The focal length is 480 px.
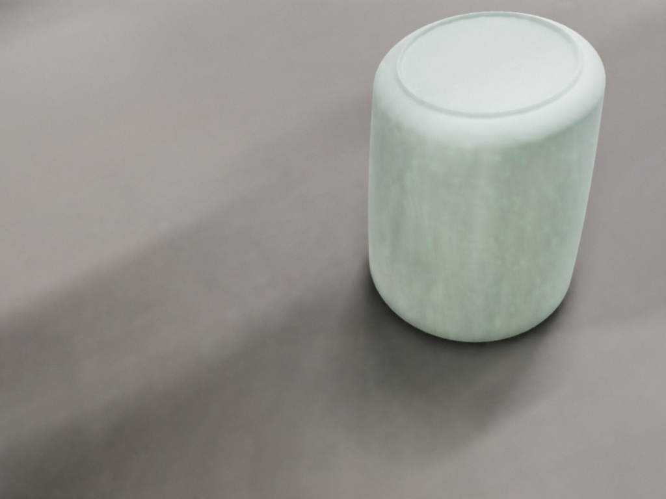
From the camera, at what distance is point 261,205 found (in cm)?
22.1

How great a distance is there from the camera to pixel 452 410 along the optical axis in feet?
0.498

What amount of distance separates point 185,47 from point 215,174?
13.6 cm

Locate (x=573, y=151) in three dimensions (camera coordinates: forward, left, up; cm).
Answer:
(11.3, -5.7, 2.3)

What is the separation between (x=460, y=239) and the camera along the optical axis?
0.421 ft

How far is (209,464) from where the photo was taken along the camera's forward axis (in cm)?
15.4

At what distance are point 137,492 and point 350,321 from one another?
89mm

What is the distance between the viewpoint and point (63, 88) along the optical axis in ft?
1.041

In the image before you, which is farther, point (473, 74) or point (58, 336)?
point (58, 336)

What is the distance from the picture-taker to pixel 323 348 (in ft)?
0.564

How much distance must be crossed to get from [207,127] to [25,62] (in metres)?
0.191

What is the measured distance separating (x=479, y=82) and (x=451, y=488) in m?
0.112

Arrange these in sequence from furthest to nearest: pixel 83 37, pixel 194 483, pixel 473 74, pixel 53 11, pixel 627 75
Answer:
1. pixel 53 11
2. pixel 83 37
3. pixel 627 75
4. pixel 194 483
5. pixel 473 74

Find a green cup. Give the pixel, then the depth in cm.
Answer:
(499,177), 11.2 cm

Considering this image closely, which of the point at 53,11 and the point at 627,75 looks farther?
the point at 53,11

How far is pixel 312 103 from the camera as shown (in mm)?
262

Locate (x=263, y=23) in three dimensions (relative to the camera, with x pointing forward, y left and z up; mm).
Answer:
(326, 48, 154)

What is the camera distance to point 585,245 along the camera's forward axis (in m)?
0.180
